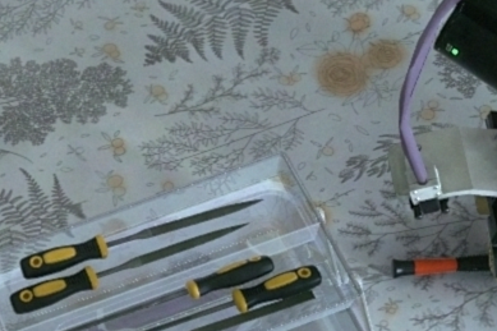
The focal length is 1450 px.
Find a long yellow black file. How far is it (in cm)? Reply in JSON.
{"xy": [76, 252], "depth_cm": 99.0}
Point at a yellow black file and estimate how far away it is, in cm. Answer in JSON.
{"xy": [279, 292], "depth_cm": 96.5}
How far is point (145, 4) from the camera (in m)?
1.25
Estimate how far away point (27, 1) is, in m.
1.25
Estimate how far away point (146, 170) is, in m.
1.17
